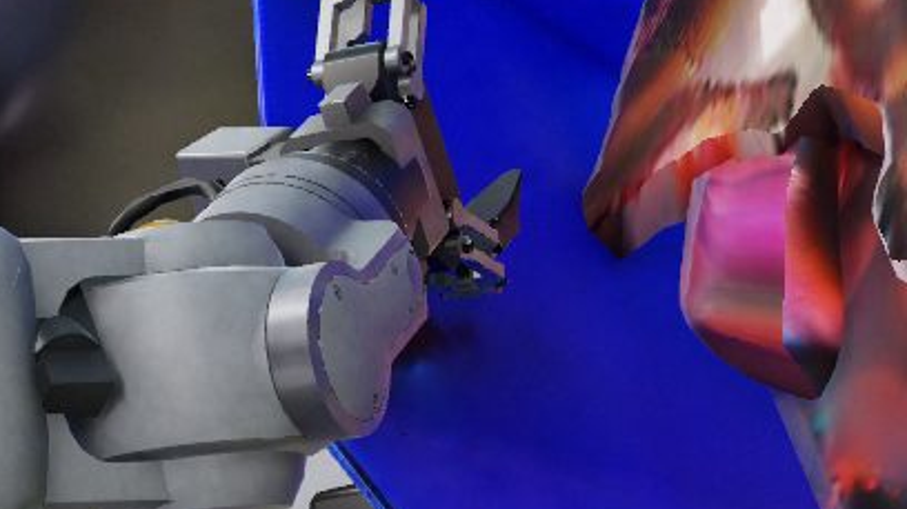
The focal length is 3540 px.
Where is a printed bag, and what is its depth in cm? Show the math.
Pixel: (772, 265)
Edge pixels: (755, 382), (771, 155)
Size in the image = sqrt((771 - 755)**2 + (382 - 155)**2) = 228 px
True size ~ 10.4 cm
Distance from the camera = focal length * true size / size in the image = 3540 * 10.4 / 228 = 161.5 cm
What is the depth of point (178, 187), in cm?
125.9
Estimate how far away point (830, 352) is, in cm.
158.7
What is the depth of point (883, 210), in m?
1.51
